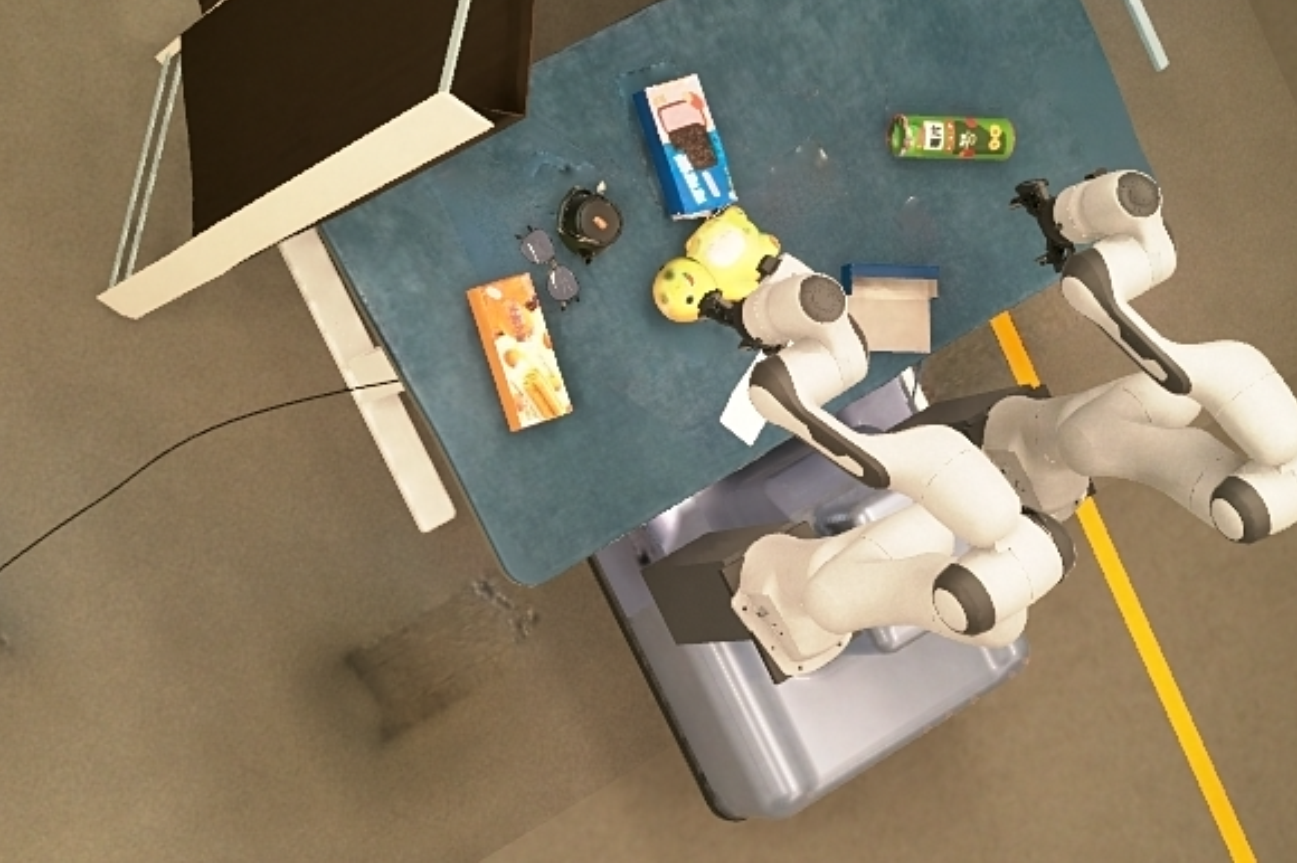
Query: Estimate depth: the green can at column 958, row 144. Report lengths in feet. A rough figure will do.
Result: 16
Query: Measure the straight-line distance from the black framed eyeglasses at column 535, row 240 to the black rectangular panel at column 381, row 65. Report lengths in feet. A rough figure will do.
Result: 2
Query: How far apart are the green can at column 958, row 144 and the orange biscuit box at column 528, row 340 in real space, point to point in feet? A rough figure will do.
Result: 3
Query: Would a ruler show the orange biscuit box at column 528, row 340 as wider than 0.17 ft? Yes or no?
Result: yes
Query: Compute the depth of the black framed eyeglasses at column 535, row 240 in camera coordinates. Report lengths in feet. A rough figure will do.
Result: 15
